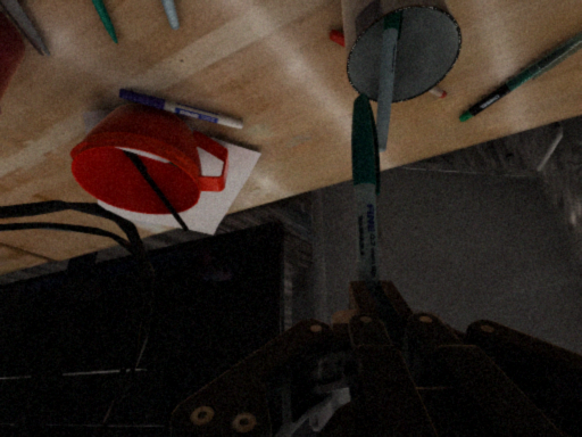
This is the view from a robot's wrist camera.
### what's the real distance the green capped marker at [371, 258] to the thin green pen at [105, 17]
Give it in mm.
306 mm

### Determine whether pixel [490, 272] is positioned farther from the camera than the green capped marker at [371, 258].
yes

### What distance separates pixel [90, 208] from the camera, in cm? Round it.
12 cm

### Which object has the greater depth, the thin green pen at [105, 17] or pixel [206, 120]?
pixel [206, 120]

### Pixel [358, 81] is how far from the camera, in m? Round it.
0.25 m

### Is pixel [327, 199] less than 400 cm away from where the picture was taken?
yes

